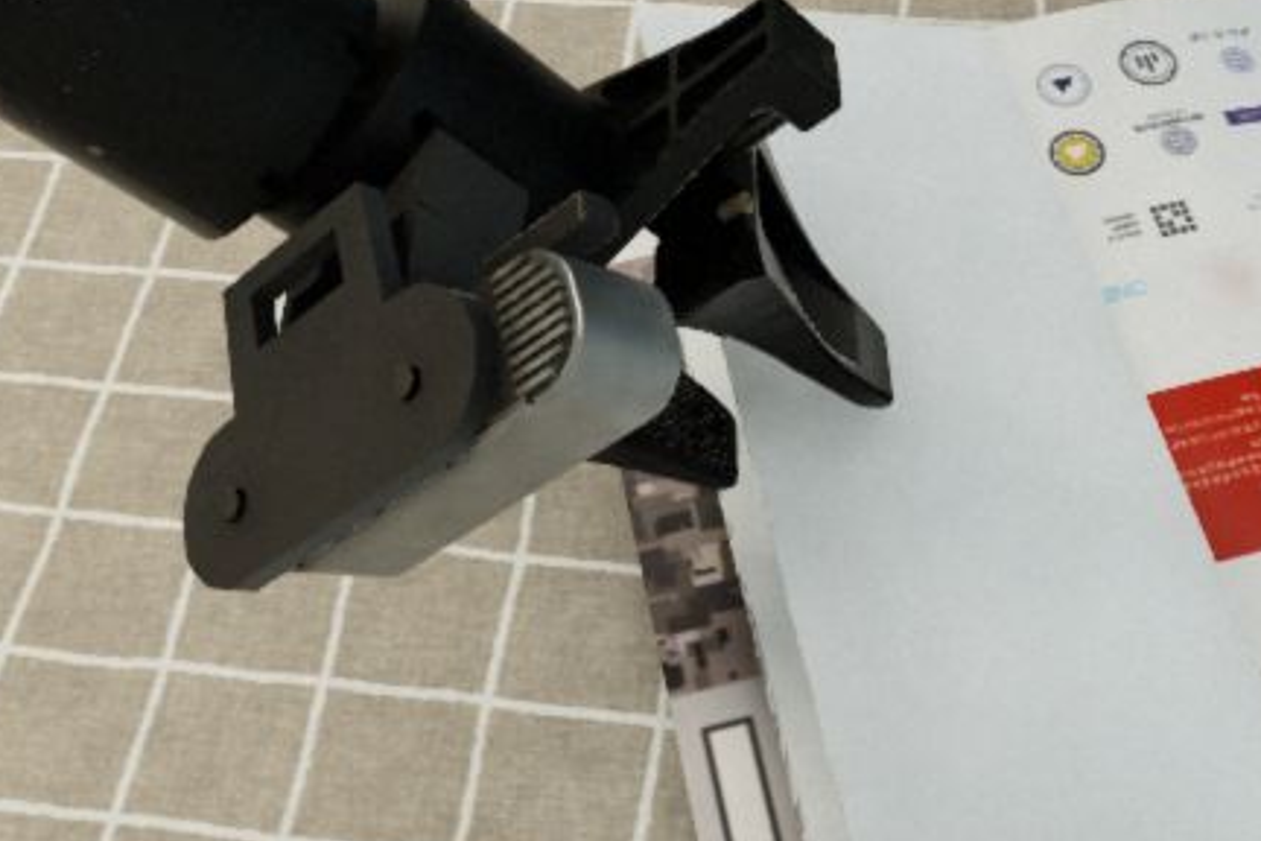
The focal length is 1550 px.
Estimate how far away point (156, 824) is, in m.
0.389
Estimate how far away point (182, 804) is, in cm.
39.1
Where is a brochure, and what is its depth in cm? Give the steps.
Location: (693, 655)
Endpoints: (668, 701), (764, 681)
Size in the image = √((764 − 668)² + (701 − 681)²) = 98 px
Real size ≈ 2.5 cm
Distance from the camera = focal length × real size / size in the image = 1550 × 2.5 / 98 = 39.5 cm
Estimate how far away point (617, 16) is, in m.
0.520
